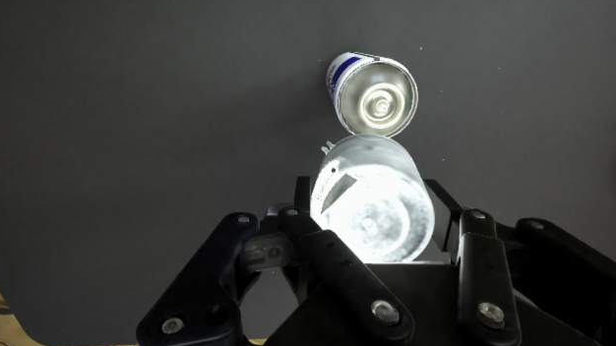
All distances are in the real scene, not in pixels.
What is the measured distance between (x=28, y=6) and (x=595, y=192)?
0.768m

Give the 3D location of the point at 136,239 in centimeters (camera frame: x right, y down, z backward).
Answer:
(-26.8, 10.4, -47.0)

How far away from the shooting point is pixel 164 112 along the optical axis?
390 millimetres

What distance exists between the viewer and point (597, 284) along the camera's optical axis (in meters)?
0.089

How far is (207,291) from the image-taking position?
3.14 inches

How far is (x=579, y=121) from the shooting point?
1.274 feet

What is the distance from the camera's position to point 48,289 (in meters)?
0.514

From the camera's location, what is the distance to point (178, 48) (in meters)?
0.360

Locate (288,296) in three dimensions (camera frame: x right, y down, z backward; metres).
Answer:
(-0.033, 0.211, -0.514)

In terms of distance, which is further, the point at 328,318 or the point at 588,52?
the point at 588,52

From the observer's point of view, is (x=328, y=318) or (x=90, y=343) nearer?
(x=328, y=318)

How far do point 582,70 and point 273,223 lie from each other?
44.7 centimetres

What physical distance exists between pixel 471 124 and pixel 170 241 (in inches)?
18.45

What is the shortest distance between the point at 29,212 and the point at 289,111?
425mm

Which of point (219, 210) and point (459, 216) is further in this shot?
point (219, 210)

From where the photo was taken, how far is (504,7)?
0.338 metres

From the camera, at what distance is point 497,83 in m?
0.371

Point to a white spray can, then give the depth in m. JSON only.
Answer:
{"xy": [365, 79], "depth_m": 0.204}
